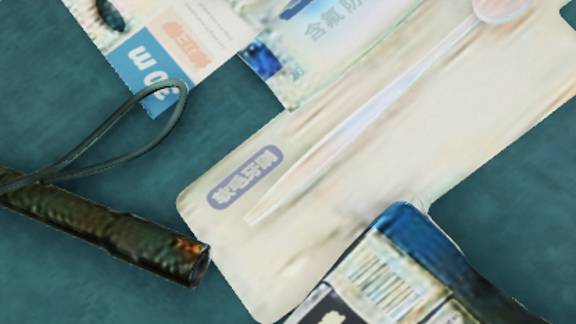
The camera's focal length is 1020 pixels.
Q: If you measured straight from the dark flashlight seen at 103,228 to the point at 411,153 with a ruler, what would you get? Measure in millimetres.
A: 148 mm
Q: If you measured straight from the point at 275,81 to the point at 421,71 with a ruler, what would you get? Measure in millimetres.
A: 70 mm
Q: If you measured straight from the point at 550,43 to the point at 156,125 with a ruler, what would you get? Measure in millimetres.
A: 194 mm
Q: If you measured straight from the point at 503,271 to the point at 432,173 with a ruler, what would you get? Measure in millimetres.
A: 56 mm
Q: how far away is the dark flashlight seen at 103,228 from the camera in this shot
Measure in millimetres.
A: 464 mm
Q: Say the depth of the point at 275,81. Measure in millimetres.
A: 498 mm
